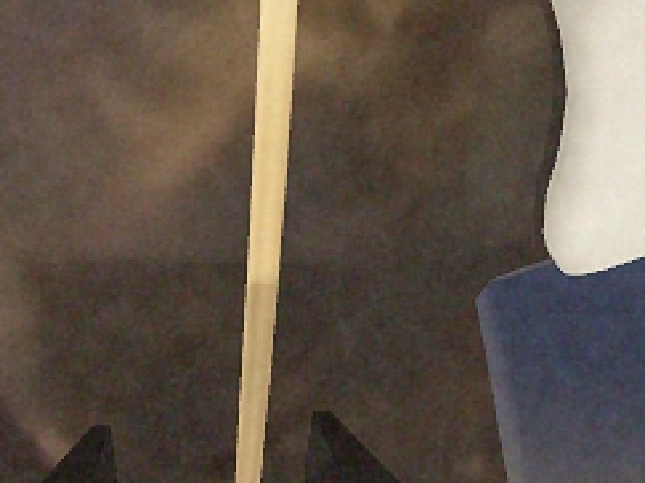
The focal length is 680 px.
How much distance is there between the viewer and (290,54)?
0.270 feet

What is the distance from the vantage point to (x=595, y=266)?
0.098 m

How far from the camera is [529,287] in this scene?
10.5 centimetres

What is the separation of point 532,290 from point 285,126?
48 millimetres

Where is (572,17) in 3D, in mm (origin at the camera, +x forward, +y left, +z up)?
(77, -31, 27)

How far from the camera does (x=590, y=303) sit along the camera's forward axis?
108 millimetres

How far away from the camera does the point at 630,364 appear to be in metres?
0.118

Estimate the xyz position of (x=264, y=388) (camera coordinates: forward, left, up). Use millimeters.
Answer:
(113, 10, -25)

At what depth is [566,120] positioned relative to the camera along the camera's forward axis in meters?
0.091

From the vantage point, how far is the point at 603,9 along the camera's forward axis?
0.073m

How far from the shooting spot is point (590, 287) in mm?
106

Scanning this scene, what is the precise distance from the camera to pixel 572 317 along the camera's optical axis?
10.9 centimetres

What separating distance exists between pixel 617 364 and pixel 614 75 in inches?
2.40

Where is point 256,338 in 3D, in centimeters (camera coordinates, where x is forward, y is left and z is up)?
(10.6, 1.0, -1.5)

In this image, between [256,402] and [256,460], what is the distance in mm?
17
